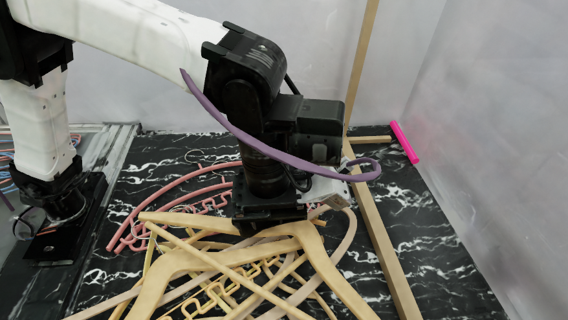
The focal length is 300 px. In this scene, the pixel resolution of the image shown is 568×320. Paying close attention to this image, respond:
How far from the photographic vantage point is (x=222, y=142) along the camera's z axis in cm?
77.2

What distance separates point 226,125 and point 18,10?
0.673ft

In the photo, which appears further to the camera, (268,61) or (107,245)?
(107,245)

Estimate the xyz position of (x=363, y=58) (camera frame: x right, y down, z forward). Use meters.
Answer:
(0.166, -0.212, 0.623)

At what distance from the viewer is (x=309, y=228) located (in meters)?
0.479

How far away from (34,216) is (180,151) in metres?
0.306

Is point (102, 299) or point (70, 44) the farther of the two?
point (102, 299)

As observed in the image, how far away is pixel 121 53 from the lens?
0.279 metres

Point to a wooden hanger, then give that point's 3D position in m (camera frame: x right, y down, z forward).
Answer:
(176,219), at (-0.163, 0.091, 0.456)

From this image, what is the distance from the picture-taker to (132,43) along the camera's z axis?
269 millimetres

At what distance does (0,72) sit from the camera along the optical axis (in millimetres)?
300

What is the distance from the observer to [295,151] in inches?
12.40

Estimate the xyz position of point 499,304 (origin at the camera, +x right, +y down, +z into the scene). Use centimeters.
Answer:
(36.9, 24.7, 50.4)

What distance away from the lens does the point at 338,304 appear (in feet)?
1.616

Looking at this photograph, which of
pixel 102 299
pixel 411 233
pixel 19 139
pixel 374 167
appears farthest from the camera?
pixel 411 233

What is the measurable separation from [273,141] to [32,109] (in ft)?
0.971

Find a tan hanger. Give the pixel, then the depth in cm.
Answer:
[332,316], 45.1 cm

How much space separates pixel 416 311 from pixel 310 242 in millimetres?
202

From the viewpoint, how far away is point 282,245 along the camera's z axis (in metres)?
0.488

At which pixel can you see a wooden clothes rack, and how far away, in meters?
(396, 281), 0.499 meters
